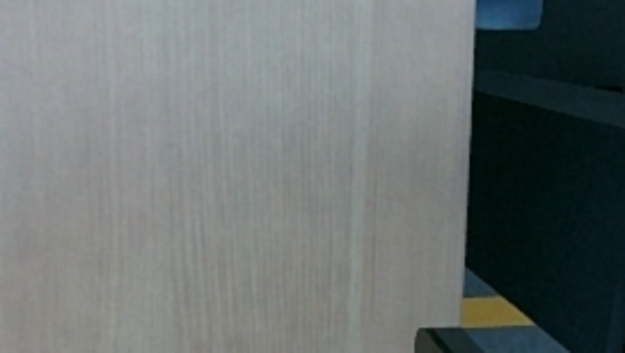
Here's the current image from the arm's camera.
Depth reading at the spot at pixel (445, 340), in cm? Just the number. 14.1
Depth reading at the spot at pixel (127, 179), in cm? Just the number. 41.9
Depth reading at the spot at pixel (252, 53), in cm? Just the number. 41.9
